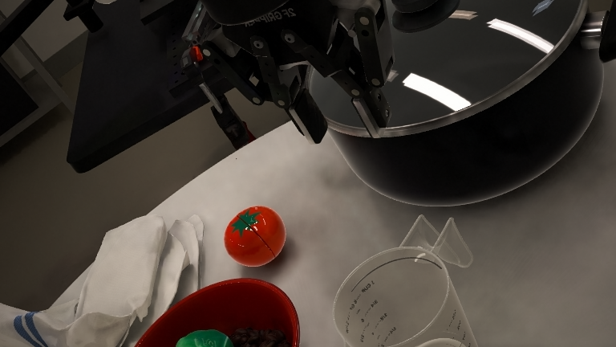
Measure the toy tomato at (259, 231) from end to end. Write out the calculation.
Actual size ≈ 5.9 cm
Opposite edges: (232, 259), (278, 213)
Size in pixels = sqrt((278 - 232)^2 + (259 - 213)^2) = 65 px
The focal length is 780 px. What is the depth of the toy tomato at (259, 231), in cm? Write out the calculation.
Distance from the camera = focal length * actual size / size in pixels = 780 * 5.9 / 65 = 70.8 cm
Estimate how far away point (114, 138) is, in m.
0.955
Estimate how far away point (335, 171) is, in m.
0.774
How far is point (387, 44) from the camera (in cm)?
48.0
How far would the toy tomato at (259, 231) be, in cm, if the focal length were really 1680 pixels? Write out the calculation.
Distance from the camera = focal length * actual size / size in pixels = 1680 * 5.9 / 65 = 152.5 cm
